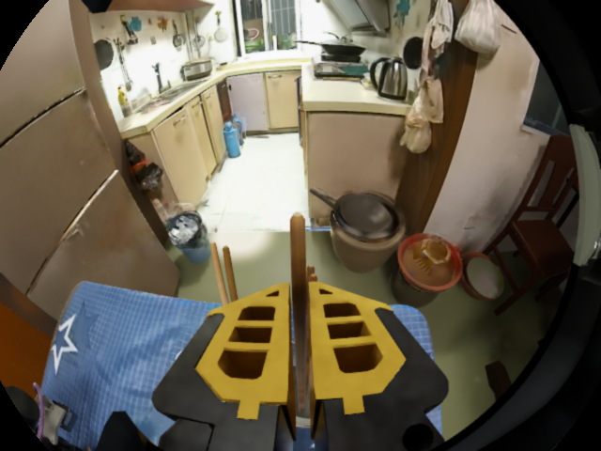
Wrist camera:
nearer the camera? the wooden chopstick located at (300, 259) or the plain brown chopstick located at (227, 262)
The wooden chopstick
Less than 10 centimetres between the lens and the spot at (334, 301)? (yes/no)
Yes
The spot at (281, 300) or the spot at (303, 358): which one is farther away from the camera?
The spot at (303, 358)
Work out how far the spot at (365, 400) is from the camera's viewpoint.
3.2 centimetres
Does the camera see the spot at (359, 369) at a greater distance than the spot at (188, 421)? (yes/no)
Yes
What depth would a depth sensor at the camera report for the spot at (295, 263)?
8.2 centimetres
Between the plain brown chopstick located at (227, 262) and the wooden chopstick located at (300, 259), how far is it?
9.5 centimetres
